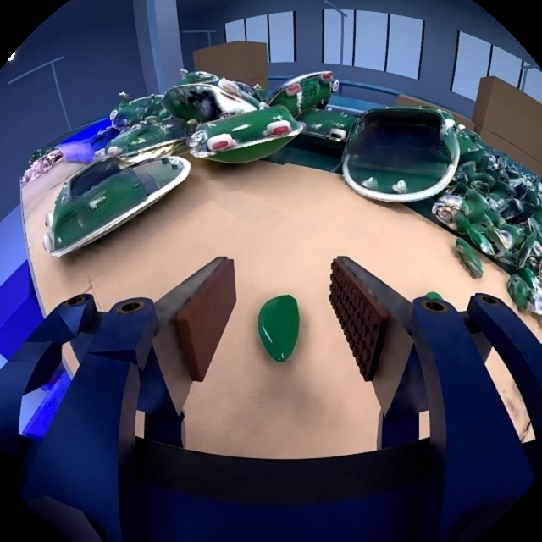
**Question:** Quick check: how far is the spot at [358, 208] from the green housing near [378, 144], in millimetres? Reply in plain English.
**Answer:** I get 117 mm.

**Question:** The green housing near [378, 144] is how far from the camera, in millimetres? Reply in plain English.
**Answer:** Close to 238 mm.

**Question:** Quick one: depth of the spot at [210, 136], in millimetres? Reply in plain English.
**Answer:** About 206 mm.

